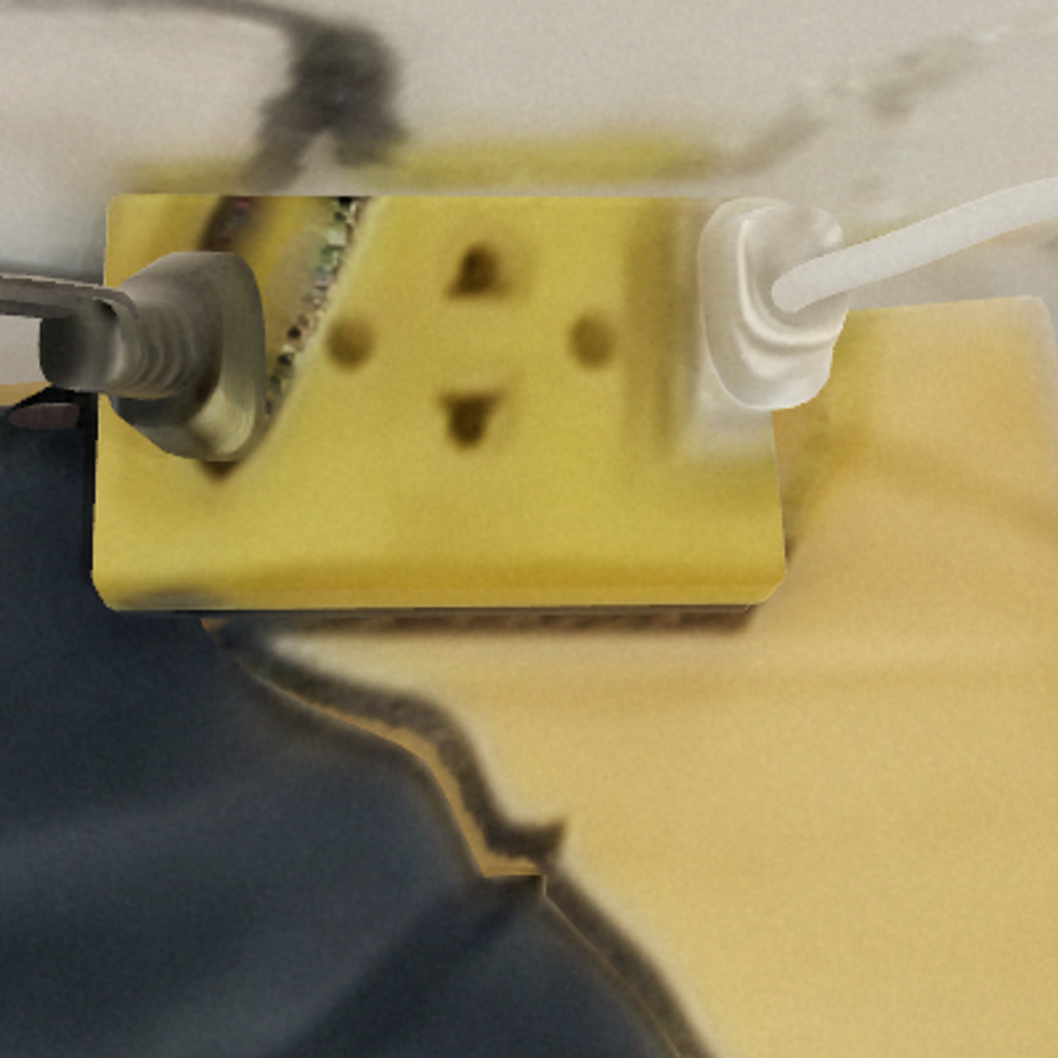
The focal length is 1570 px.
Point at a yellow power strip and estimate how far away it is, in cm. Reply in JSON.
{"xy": [391, 414], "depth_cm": 22.2}
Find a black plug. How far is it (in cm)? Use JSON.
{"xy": [194, 377], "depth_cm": 18.1}
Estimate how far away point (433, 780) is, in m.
0.223
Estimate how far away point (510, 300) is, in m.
0.228
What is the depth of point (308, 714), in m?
0.227
